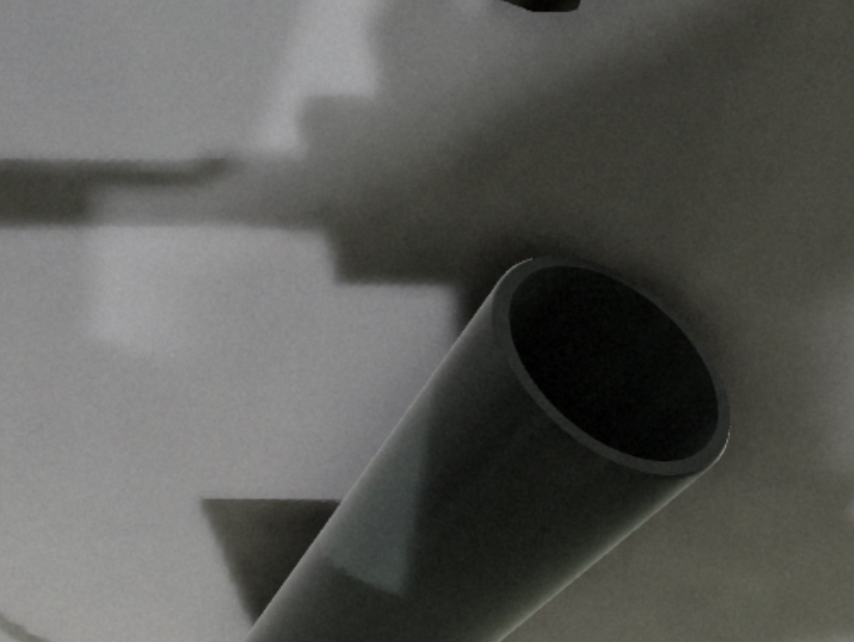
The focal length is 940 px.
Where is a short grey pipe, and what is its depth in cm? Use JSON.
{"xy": [557, 481], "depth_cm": 8.2}
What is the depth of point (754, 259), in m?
0.095
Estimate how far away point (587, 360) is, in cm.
10.3
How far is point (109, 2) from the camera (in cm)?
7.7
